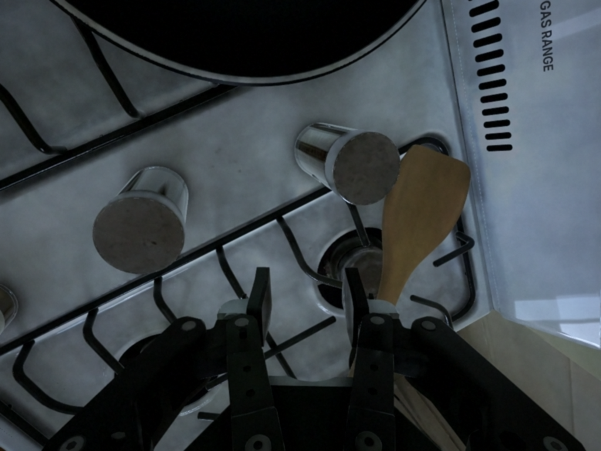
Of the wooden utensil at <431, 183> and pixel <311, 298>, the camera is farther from pixel <311, 298>.
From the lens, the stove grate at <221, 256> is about 27.1 centimetres away.
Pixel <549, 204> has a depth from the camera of 28.4 centimetres.
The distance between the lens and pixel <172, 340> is 11.8 centimetres.
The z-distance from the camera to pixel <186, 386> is 12.6 centimetres.
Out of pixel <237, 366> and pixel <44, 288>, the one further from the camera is pixel <44, 288>.
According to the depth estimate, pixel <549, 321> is 35.4 centimetres from the camera.
